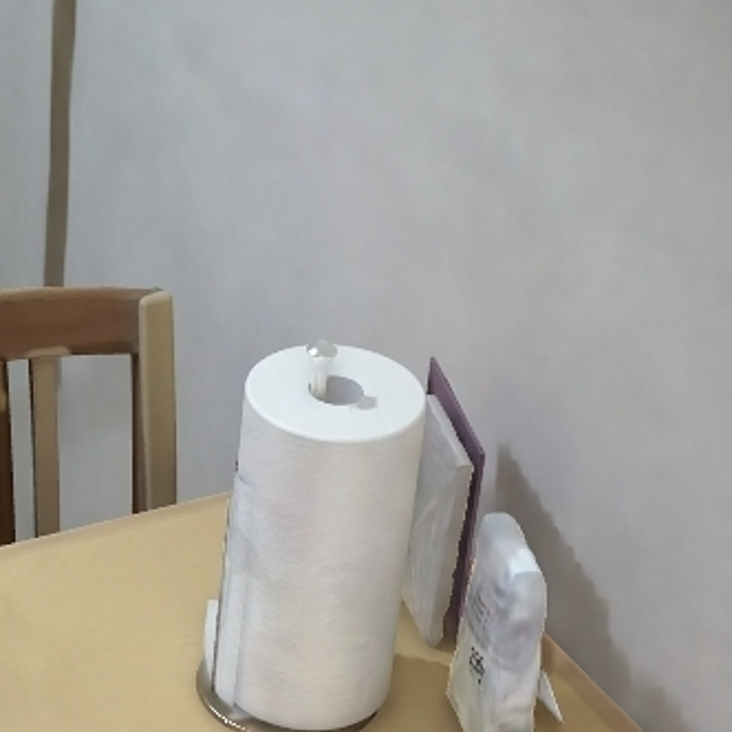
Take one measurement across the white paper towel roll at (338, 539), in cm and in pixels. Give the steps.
Actual span: about 12.4 cm
Edges: (251, 530), (407, 547)
Apparent span = sqrt((407 - 251)^2 + (547 - 530)^2) = 157 px
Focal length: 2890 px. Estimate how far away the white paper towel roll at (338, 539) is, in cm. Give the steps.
Distance = focal length * actual span / apparent span = 2890 * 12.4 / 157 = 228.3 cm
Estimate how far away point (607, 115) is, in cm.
221.2
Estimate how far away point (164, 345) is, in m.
2.694
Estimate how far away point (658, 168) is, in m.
2.169
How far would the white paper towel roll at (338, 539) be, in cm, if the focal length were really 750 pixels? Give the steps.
Distance = focal length * actual span / apparent span = 750 * 12.4 / 157 = 59.2 cm
